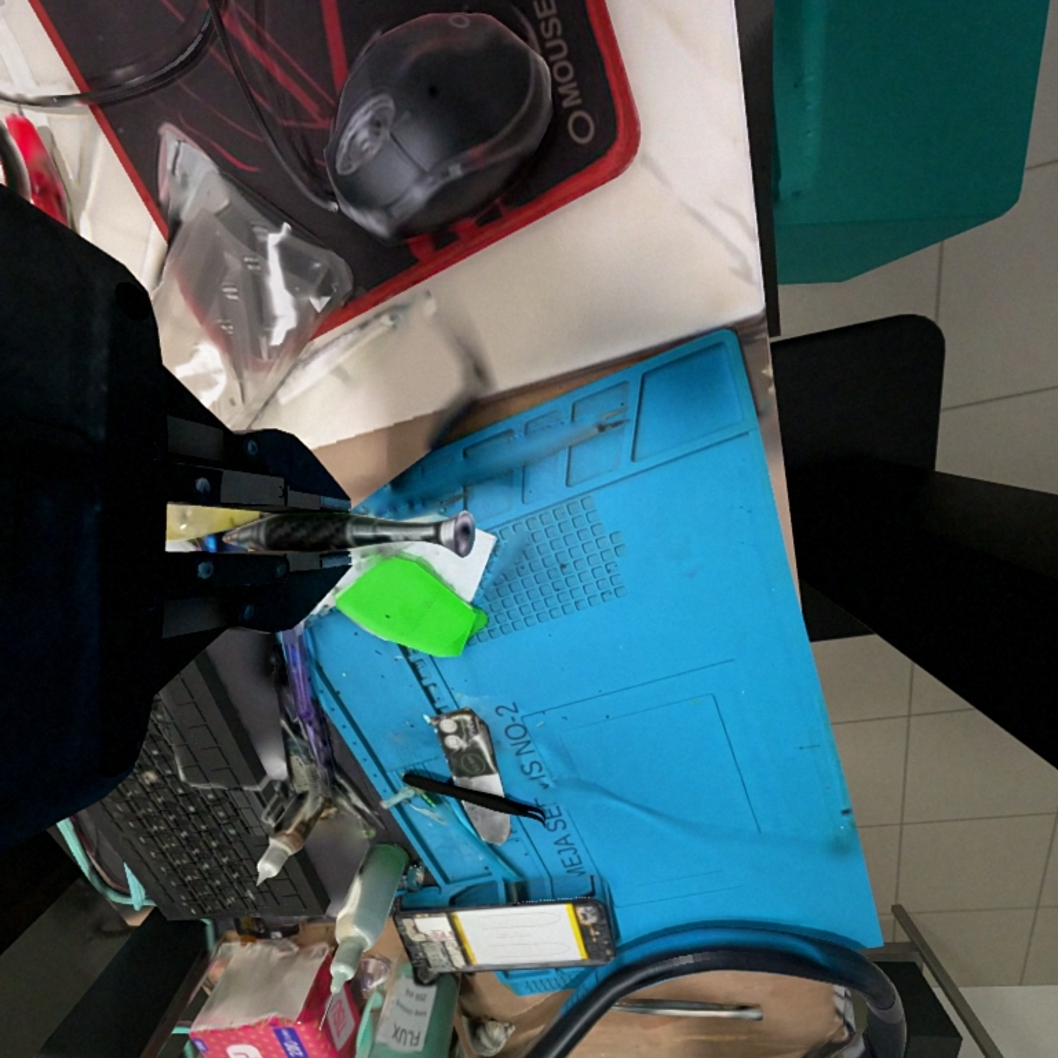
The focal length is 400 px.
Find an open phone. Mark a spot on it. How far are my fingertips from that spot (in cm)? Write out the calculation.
Where the fingertips would meet: at (311, 531), depth ≈ 15.5 cm
Open phone: at (491, 940), depth ≈ 31.3 cm
Forward = object depth - fingertip depth = 31.3 - 15.5 = 15.8 cm
Right of the fingertips ≈ 5.3 cm
Down from the fingertips ≈ 31.9 cm
Total distance = √(forward² + right² + down²) = √(15.8² + 5.3² + 31.9²) = 36.0 cm
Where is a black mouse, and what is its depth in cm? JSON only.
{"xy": [440, 92], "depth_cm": 13.6}
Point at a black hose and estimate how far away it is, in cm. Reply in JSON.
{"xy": [750, 951], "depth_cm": 28.8}
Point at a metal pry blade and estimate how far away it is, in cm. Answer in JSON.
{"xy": [480, 768], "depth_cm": 27.6}
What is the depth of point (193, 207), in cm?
18.2
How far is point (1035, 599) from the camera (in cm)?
30.0
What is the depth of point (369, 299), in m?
0.19
